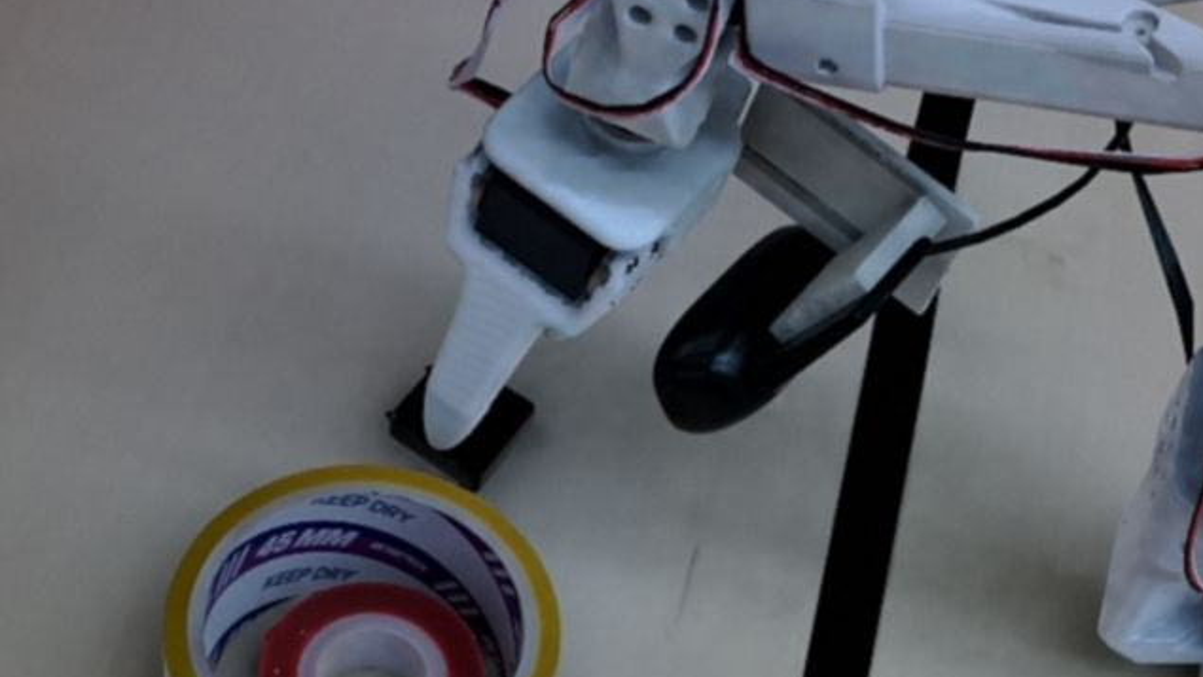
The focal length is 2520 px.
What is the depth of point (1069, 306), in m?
0.761
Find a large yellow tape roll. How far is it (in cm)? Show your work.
Pixel: (285, 543)
Edge pixels: (165, 668), (556, 668)
Size in the image = 556 − 165 = 391 px
True size ≈ 9.2 cm
Depth = focal length × true size / size in the image = 2520 × 9.2 / 391 = 59.3 cm
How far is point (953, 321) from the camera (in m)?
0.750
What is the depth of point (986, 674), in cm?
67.8
